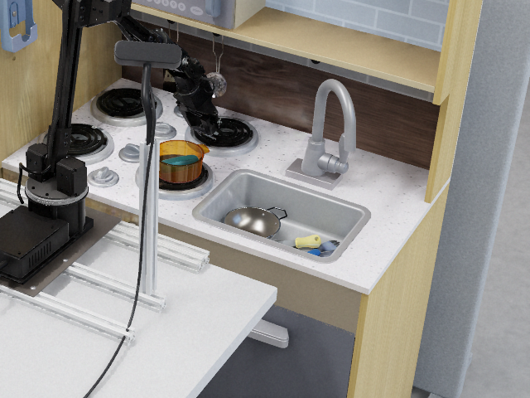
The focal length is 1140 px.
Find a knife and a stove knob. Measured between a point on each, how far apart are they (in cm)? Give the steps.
Knife: at (306, 240), depth: about 191.9 cm
Stove knob: at (105, 172), depth: about 193.4 cm
Offset in the image plane: about 36.0 cm
Depth offset = 193.4 - 191.9 = 1.5 cm
Distance = sqrt(offset in the image plane^2 + depth offset^2) = sqrt(36.0^2 + 1.5^2) = 36.0 cm
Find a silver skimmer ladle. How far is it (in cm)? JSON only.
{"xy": [217, 95], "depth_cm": 209.8}
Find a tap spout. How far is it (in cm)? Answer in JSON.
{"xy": [320, 102], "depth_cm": 190.6}
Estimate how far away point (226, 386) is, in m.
1.980
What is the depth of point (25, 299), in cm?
164.6
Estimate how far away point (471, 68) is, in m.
2.005
